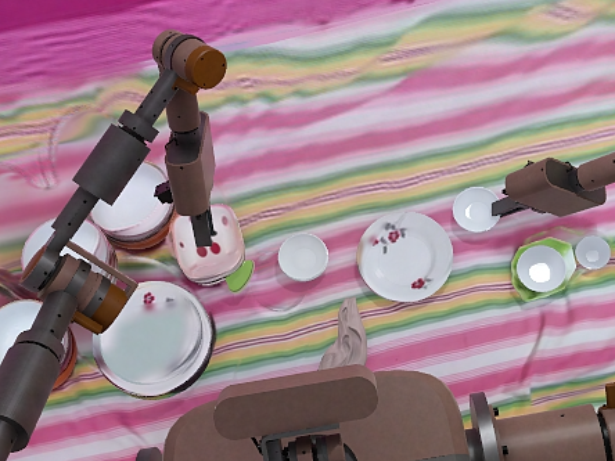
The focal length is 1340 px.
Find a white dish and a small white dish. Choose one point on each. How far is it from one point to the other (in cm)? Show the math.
White dish: at (542, 260), depth ≈ 214.3 cm
Small white dish: at (466, 202), depth ≈ 217.2 cm
Gap in the image plane ≈ 15.3 cm
Depth gap = 217.2 − 214.3 = 2.9 cm
Total distance = √(gap in the image plane² + depth gap²) = √(15.3² + 2.9²) = 15.6 cm
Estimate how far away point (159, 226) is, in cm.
208.5
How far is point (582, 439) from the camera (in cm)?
145.8
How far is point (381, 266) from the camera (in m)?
2.144
